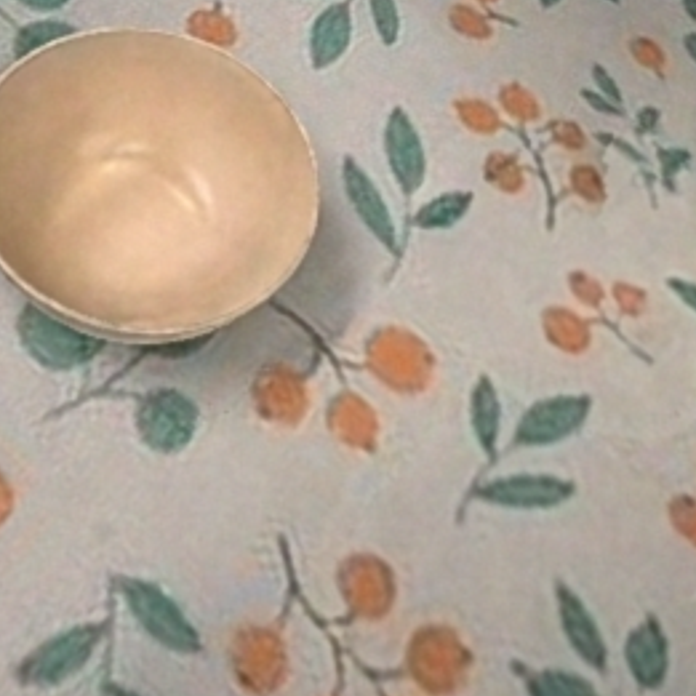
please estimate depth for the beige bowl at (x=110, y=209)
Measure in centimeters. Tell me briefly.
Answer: It's about 31.6 cm away.
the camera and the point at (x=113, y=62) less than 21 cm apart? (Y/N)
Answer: N
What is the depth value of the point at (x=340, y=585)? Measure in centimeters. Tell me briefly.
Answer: The camera is 30.6 cm from the point at (x=340, y=585).
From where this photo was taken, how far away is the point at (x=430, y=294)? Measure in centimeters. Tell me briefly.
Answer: Approximately 35.6 cm.
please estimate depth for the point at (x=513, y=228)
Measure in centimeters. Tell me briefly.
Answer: It's roughly 38.1 cm from the lens.
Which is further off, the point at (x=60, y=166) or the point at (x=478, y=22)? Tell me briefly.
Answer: The point at (x=478, y=22) is farther.
